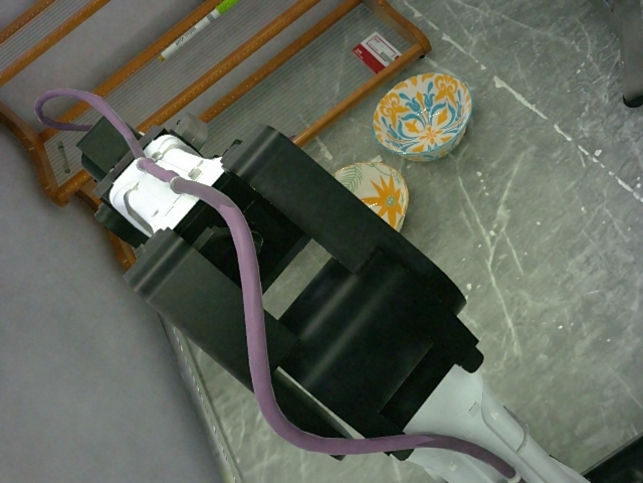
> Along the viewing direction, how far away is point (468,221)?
29.2 inches
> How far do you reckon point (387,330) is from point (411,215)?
20.1 inches
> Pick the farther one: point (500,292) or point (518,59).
Point (518,59)
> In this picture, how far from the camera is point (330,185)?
10.9 inches
